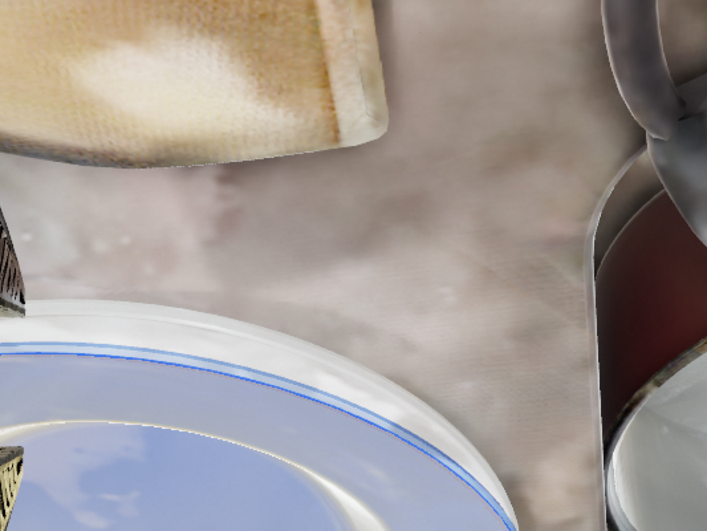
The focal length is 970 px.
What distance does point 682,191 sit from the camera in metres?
0.208

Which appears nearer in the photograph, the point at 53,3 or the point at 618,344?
the point at 53,3

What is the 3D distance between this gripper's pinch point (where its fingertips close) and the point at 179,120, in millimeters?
65

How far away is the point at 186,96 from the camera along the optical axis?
0.674ft

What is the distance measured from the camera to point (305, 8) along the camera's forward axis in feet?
0.627

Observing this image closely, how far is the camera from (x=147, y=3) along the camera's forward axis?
0.190 meters

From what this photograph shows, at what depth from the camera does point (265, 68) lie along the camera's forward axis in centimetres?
20.1

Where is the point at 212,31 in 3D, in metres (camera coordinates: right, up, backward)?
(-0.028, 0.047, -0.195)

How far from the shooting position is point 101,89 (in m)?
0.204

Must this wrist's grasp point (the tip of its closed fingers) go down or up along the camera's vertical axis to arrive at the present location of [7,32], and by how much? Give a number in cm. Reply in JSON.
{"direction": "up", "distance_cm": 7.0}

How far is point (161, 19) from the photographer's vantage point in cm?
19.3

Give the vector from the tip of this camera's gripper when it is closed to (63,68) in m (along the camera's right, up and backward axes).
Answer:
(0.012, 0.064, -0.001)

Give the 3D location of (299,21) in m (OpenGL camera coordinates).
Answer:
(-0.011, 0.048, -0.193)

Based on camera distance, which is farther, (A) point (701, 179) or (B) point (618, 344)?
(B) point (618, 344)

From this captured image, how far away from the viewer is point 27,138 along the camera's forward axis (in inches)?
8.39

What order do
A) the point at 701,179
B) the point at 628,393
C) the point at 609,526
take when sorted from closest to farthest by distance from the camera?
the point at 701,179
the point at 628,393
the point at 609,526

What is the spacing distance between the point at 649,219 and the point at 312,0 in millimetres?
228

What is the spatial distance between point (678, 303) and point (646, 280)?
0.98 inches

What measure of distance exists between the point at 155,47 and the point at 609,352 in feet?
0.774

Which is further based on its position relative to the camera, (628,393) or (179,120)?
(628,393)

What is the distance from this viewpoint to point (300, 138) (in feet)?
0.701

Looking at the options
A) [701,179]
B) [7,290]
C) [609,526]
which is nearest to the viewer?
[7,290]

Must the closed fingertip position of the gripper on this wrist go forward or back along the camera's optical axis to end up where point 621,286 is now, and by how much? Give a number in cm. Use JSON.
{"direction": "forward", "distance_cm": 17.8}

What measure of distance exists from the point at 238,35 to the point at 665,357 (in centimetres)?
20.1

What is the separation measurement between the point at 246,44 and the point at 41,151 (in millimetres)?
55

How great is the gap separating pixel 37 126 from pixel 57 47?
0.022 m

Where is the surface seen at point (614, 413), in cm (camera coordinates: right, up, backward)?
(9.5, -5.4, -35.3)
